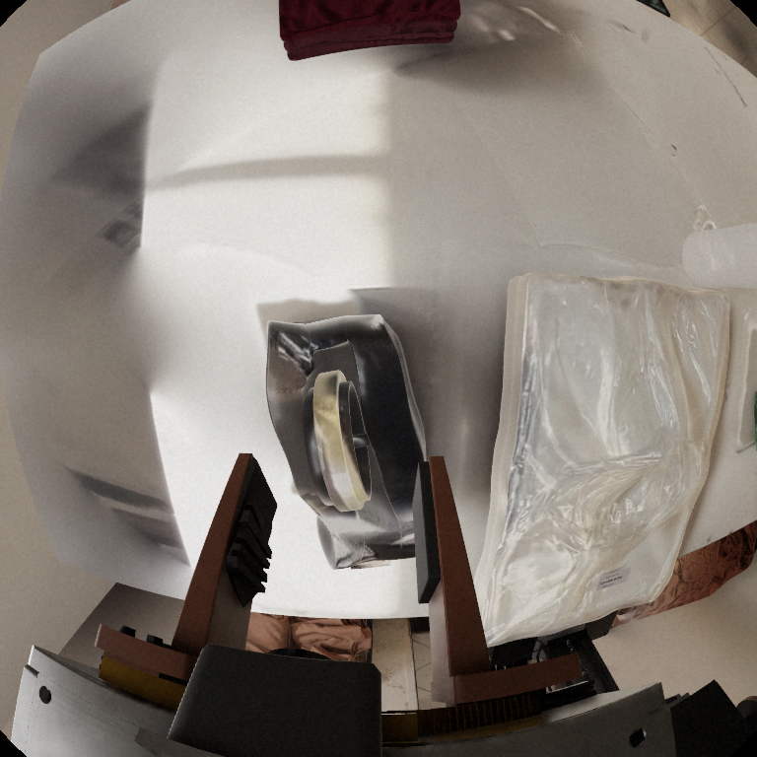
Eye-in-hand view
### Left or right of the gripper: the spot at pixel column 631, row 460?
Right

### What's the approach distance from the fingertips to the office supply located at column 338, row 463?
Roughly 0.045 m

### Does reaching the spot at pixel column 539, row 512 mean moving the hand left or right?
Right

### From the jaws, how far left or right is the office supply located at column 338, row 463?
0.008 m to the left

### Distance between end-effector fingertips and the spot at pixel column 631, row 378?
Roughly 0.249 m

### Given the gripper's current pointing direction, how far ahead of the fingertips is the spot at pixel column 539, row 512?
Roughly 0.065 m

